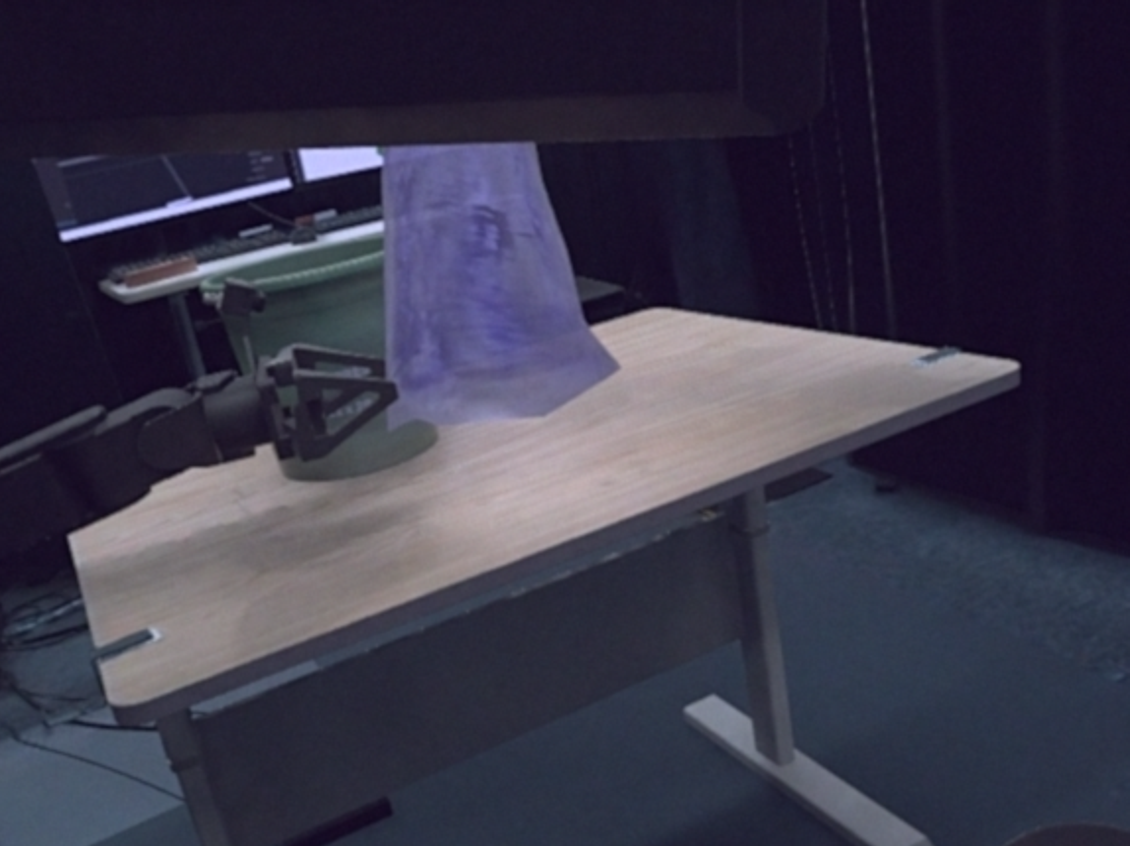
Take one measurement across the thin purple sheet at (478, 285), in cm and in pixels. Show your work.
True size: about 15.0 cm
Edge pixels: (384, 289), (574, 282)
Apparent size = sqrt((574 - 384)^2 + (289 - 282)^2) = 190 px
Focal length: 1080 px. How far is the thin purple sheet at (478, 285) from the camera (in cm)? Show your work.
Distance from the camera = focal length * true size / apparent size = 1080 * 15.0 / 190 = 85.3 cm
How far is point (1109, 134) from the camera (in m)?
1.636
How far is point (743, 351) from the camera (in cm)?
117.2
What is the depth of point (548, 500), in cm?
86.3
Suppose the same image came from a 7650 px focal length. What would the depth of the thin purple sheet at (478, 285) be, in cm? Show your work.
Distance from the camera = focal length * true size / apparent size = 7650 * 15.0 / 190 = 603.9 cm
